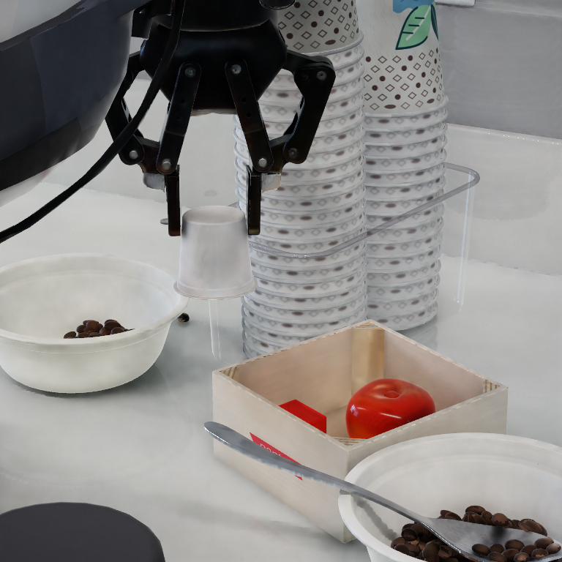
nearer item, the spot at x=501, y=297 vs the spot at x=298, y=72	spot at x=298, y=72
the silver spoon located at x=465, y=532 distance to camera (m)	0.97
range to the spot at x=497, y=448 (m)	1.01
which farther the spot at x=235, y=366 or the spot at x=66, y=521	spot at x=235, y=366
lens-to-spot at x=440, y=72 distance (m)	1.22
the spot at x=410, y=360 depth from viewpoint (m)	1.12
